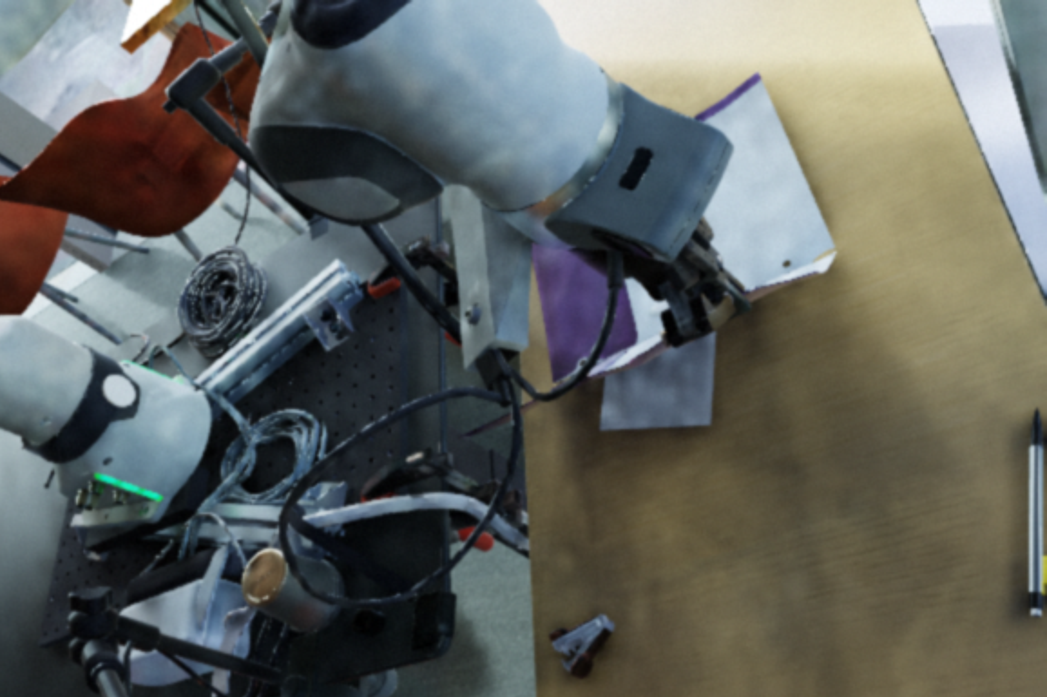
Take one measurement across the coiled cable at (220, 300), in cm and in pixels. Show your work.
Physical size ≈ 14.5 cm
Endpoints: (197, 349), (244, 253)
Apparent size = √((244 − 197)² + (349 − 253)²) = 107 px
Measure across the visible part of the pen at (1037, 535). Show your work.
Physical size ≈ 14.9 cm
Endpoints: (1037, 407), (1037, 617)
Apparent size = 617 − 407 = 210 px
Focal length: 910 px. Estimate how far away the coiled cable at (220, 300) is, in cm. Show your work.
Distance = focal length × physical size / apparent size = 910 × 14.5 / 107 = 123.3 cm
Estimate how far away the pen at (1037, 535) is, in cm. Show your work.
Distance = focal length × physical size / apparent size = 910 × 14.9 / 210 = 64.6 cm
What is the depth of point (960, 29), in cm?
166.7
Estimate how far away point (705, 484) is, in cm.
78.3
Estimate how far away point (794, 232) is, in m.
0.828
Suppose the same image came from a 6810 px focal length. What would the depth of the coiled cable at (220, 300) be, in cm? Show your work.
Distance = focal length × physical size / apparent size = 6810 × 14.5 / 107 = 922.9 cm
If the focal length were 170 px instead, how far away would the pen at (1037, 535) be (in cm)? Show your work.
Distance = focal length × physical size / apparent size = 170 × 14.9 / 210 = 12.1 cm
